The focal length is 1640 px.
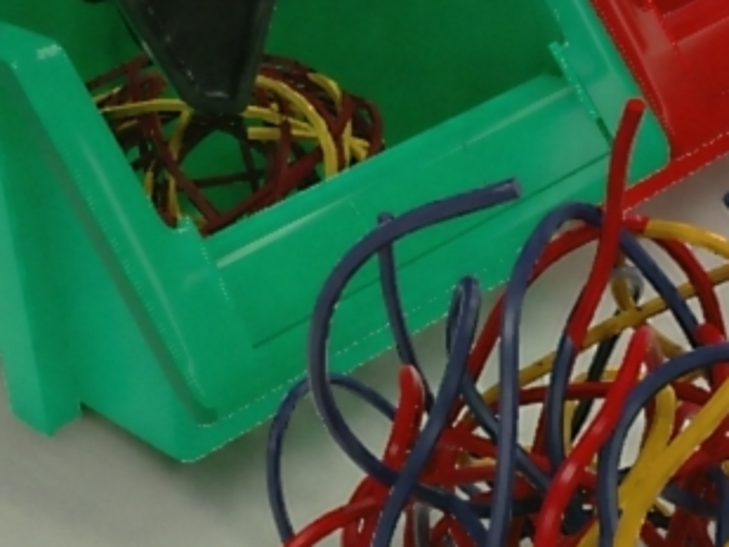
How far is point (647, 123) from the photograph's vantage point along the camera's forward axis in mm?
324

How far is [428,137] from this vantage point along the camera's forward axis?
0.300m

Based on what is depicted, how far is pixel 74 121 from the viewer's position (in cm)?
25.7

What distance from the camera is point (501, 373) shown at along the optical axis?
0.183 meters

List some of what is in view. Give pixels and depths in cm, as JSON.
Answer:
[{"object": "dark blue cable", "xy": [463, 307], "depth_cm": 19.4}]

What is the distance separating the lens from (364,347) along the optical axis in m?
0.309

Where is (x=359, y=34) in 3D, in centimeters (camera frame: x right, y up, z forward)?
(-0.1, 5.3, 36.2)

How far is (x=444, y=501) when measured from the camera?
196 millimetres

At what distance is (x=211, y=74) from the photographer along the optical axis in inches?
11.12

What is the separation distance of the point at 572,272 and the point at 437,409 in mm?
159

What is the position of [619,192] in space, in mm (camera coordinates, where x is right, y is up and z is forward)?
(30, 10, 196)

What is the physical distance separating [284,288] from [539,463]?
0.271ft

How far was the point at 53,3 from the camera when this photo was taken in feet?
1.364
